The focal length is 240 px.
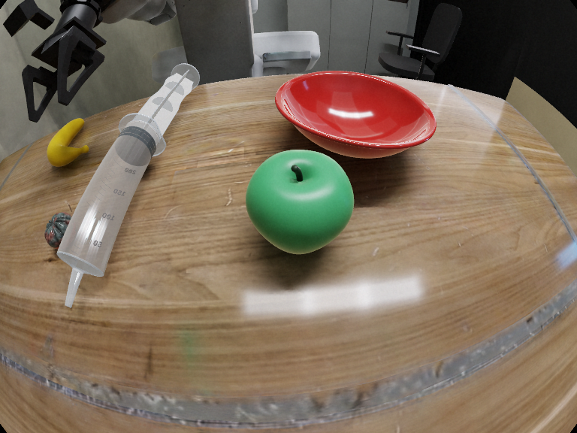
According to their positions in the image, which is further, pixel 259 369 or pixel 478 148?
pixel 478 148

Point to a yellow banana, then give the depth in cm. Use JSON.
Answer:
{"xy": [60, 143], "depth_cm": 27.0}

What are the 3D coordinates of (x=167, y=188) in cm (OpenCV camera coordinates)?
(-12.3, -2.9, 22.7)

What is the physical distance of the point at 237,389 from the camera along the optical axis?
4.85 inches

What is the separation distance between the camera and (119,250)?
184mm

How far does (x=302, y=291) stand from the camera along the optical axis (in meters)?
0.163

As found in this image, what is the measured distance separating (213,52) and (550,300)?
2.605ft

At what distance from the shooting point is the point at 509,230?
18.3 centimetres

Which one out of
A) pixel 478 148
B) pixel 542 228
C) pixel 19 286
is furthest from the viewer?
pixel 478 148

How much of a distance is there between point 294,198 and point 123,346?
6.44 inches

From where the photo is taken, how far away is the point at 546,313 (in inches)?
4.93

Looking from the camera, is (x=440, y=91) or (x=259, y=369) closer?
(x=259, y=369)

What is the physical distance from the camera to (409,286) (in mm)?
161

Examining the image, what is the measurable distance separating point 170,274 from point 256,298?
0.236ft

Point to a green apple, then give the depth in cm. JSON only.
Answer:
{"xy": [306, 215], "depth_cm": 12.6}

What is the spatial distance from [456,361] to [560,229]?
0.260 m

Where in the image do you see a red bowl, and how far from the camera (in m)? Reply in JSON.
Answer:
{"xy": [307, 103], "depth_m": 0.260}

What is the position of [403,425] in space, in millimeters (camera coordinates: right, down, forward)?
(72, 131, 102)

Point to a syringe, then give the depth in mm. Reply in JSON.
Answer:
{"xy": [85, 246], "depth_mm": 140}

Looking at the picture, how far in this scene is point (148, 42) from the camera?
1196mm

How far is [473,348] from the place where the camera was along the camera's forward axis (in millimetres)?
125
